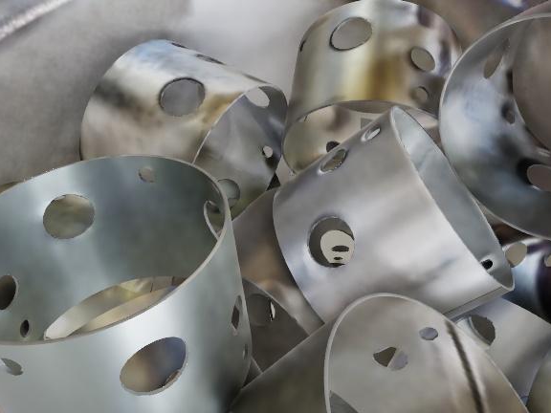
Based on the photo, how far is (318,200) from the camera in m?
0.236

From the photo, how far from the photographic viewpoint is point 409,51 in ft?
0.889

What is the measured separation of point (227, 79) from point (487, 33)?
4.90 inches

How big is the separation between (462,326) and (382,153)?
0.132 meters

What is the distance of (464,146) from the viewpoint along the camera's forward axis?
27.0 centimetres

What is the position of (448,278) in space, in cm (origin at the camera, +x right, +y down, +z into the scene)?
(7.2, 3.0, 21.4)

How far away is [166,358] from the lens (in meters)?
0.210

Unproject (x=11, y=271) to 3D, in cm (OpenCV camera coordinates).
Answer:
(-11.2, 2.7, 21.8)

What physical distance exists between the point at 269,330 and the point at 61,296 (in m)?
0.136

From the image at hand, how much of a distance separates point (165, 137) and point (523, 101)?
0.718 ft

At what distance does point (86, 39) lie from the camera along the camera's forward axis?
280 mm

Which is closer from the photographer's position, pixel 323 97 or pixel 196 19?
pixel 323 97

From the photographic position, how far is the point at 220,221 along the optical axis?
0.334 metres

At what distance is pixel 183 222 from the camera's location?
0.238 m

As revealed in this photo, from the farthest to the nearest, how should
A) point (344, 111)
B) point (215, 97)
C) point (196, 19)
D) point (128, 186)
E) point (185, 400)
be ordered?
point (344, 111), point (196, 19), point (215, 97), point (128, 186), point (185, 400)

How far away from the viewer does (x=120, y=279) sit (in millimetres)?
263

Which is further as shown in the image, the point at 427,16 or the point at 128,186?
the point at 427,16

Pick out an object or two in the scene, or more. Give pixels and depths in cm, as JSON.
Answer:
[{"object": "punched metal sleeve", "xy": [492, 146], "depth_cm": 28.2}]
